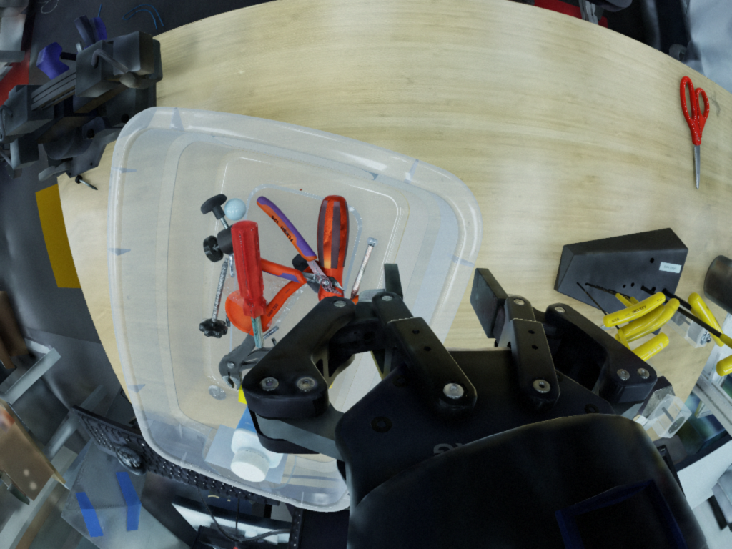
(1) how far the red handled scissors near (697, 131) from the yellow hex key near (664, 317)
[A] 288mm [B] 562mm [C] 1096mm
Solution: [A] 288mm
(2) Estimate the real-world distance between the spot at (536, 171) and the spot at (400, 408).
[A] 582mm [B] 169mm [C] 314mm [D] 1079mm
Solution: [C] 314mm
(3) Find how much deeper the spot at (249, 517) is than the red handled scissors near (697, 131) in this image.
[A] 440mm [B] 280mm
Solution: [B] 280mm
